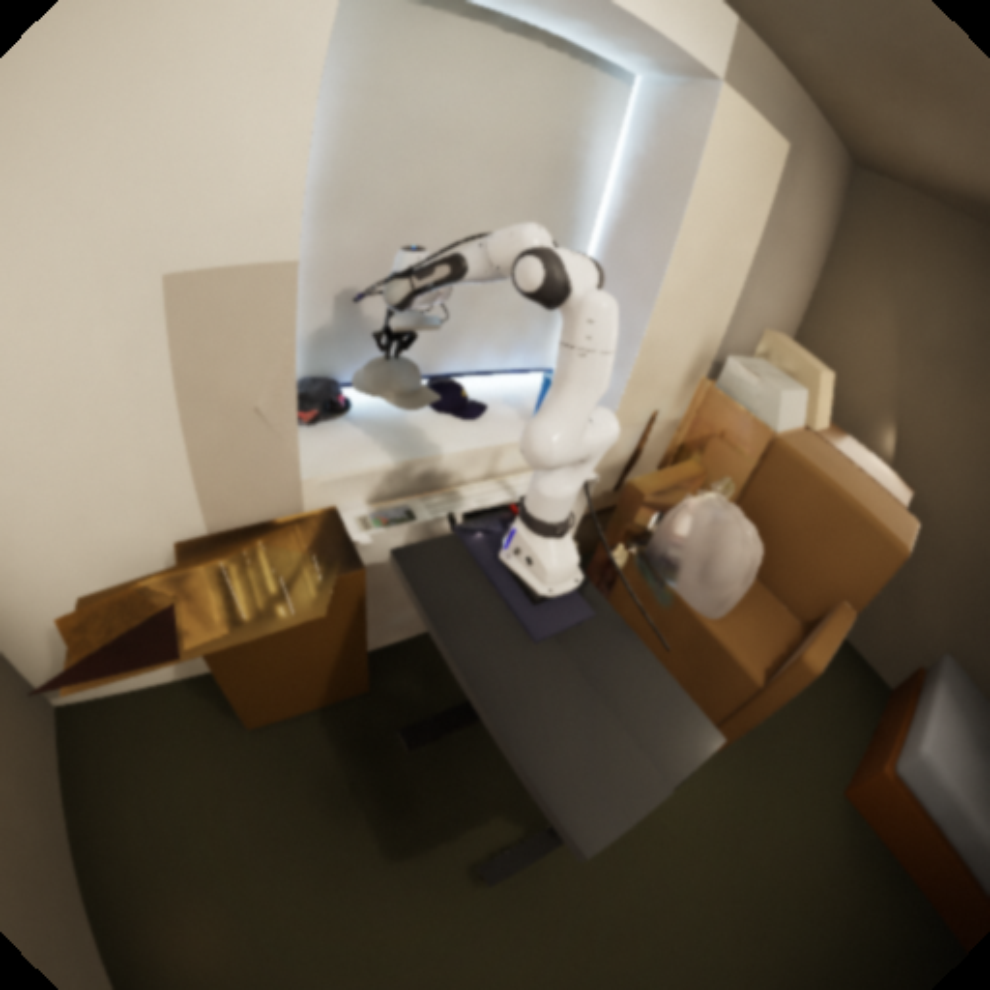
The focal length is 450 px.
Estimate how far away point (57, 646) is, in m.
0.957
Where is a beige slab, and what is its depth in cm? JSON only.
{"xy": [801, 358], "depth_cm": 188.7}
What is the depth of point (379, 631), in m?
1.669
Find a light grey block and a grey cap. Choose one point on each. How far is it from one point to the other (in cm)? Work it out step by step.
Light grey block: at (760, 389), depth: about 172.8 cm
Grey cap: at (379, 376), depth: about 123.2 cm
Offset in the image plane: about 150.1 cm
Depth offset = 172.8 - 123.2 = 49.6 cm
Distance = sqrt(offset in the image plane^2 + depth offset^2) = sqrt(150.1^2 + 49.6^2) = 158.1 cm
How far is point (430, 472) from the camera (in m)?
1.442
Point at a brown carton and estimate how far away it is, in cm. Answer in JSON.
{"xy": [267, 662], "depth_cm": 115.2}
